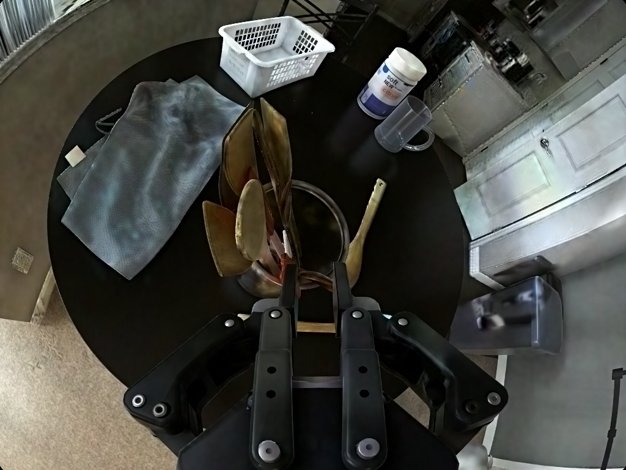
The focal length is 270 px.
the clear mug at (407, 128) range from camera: 616 mm
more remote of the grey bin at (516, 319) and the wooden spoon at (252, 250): the grey bin
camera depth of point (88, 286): 325 mm
